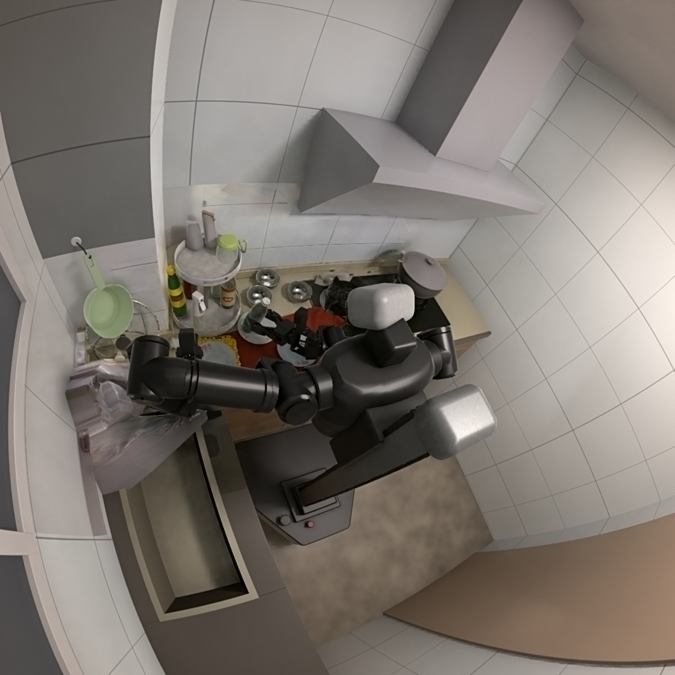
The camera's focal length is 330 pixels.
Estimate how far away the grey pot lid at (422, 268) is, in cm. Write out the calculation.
Physical size ≈ 26.7 cm
Edges: (406, 252), (443, 288)
Size in the image = sqrt((443 - 406)^2 + (288 - 252)^2) = 52 px
Distance from the camera = focal length * physical size / size in the image = 330 * 26.7 / 52 = 169.4 cm
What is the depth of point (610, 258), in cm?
109.5
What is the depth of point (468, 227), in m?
1.810
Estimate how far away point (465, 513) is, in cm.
198.3
